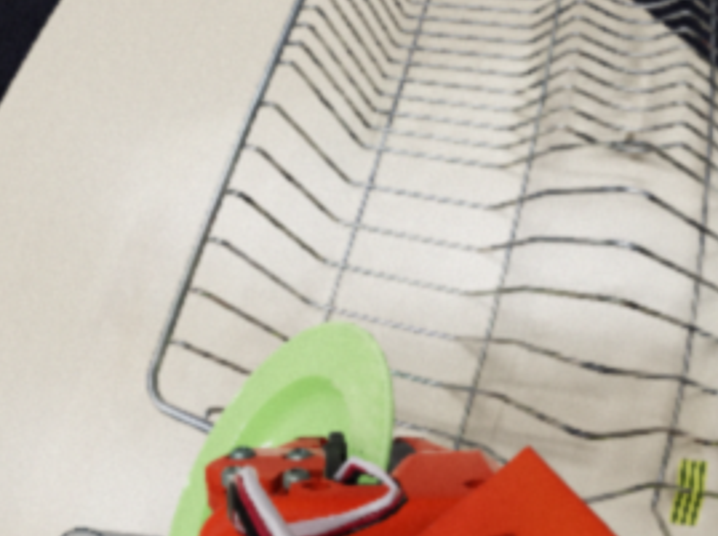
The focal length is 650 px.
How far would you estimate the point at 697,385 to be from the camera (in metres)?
0.289

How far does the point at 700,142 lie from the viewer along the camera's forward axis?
33.9 cm

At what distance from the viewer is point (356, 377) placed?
0.198m

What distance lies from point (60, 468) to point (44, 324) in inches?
4.21

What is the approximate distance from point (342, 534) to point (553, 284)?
27.8cm

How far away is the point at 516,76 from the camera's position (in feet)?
1.264

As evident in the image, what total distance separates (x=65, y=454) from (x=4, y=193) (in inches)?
9.32

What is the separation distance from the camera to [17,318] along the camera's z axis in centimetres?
44.4

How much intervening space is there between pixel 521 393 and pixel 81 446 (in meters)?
0.278

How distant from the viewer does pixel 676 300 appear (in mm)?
319

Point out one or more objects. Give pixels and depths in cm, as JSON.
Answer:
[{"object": "metal dish rack", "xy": [193, 260], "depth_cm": 29.8}]

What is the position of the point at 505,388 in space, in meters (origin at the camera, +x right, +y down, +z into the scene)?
(0.077, 0.064, 0.332)

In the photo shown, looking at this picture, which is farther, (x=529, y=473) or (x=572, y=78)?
(x=572, y=78)

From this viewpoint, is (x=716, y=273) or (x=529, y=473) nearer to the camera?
(x=529, y=473)

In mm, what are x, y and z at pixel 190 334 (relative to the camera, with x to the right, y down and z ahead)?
(-104, 43, 396)

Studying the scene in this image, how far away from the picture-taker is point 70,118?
0.496 meters

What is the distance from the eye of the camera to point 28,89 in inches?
20.86

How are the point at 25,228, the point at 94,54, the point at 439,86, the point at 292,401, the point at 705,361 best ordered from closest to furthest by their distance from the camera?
1. the point at 292,401
2. the point at 705,361
3. the point at 439,86
4. the point at 25,228
5. the point at 94,54
